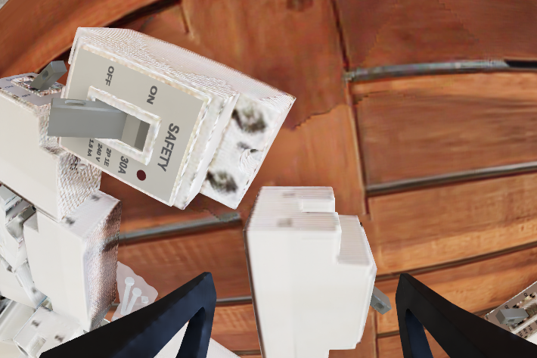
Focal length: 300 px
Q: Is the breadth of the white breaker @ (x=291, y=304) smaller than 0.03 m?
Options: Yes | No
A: No
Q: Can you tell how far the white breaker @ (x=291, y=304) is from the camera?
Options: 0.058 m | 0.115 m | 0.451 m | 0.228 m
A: 0.115 m
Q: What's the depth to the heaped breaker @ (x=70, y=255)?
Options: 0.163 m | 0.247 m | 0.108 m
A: 0.108 m
